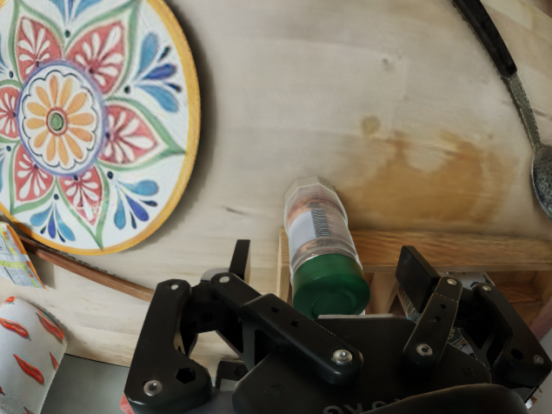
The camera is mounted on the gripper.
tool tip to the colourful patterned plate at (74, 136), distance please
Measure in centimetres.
21.7

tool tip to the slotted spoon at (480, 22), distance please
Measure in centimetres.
20.6

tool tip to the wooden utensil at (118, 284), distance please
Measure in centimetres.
23.0

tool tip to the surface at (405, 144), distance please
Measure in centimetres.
11.6

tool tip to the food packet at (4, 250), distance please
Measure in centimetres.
33.1

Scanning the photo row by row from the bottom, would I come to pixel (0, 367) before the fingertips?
yes

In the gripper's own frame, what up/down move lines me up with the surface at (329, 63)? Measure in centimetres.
11.4 up

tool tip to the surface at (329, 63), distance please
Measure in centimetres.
12.7

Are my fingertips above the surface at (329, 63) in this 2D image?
no

